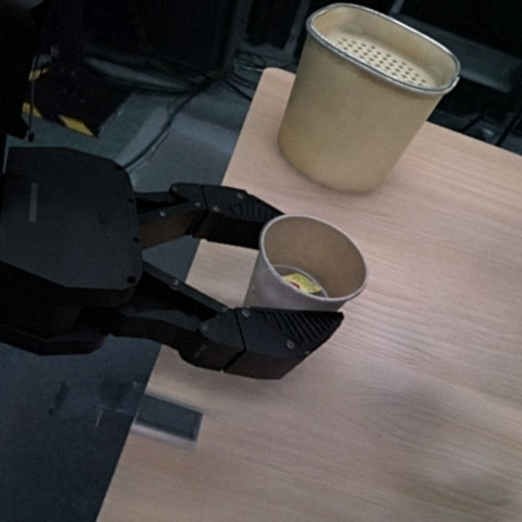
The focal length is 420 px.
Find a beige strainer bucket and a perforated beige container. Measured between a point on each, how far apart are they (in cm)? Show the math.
Beige strainer bucket: pixel (359, 145), depth ≈ 39.9 cm
Perforated beige container: pixel (335, 15), depth ≈ 43.2 cm
Gap in the image plane ≈ 14.4 cm
Depth gap = 43.2 - 39.9 = 3.3 cm
Total distance = √(gap in the image plane² + depth gap²) = √(14.4² + 3.3²) = 14.8 cm
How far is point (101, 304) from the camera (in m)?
0.168
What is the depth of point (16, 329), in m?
0.175
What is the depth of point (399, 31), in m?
0.444
